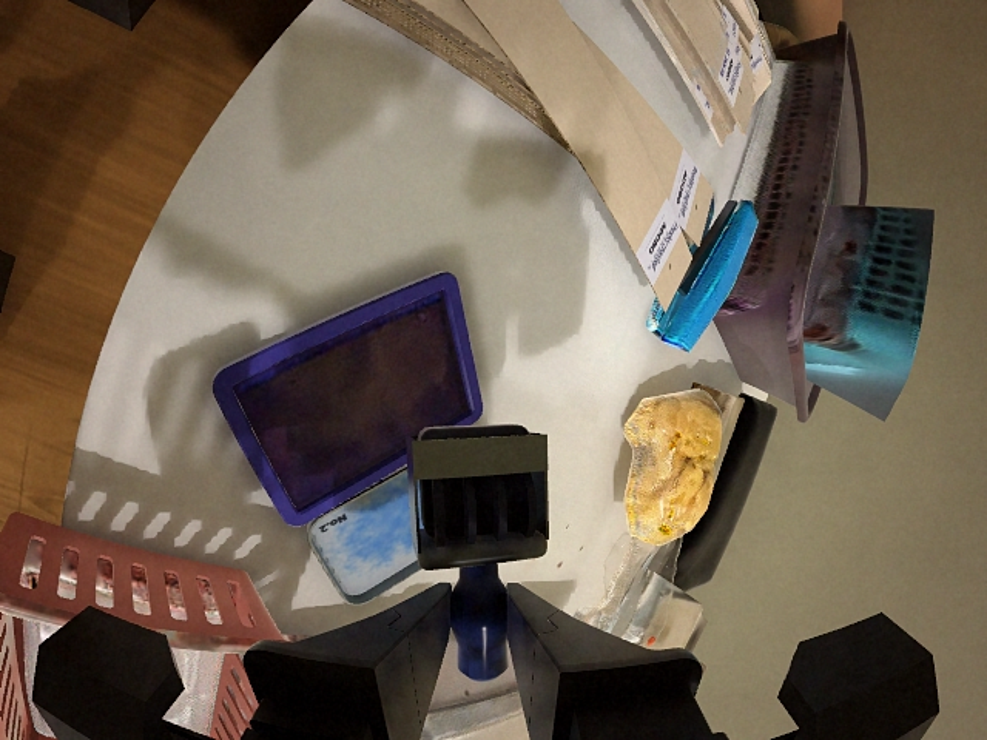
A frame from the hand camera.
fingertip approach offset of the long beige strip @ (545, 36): 3.6cm
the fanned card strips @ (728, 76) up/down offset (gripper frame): Up: 26.5cm
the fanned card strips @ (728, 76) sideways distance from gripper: Right: 16.6cm
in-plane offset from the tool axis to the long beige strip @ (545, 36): Right: 2.4cm, up: 20.9cm
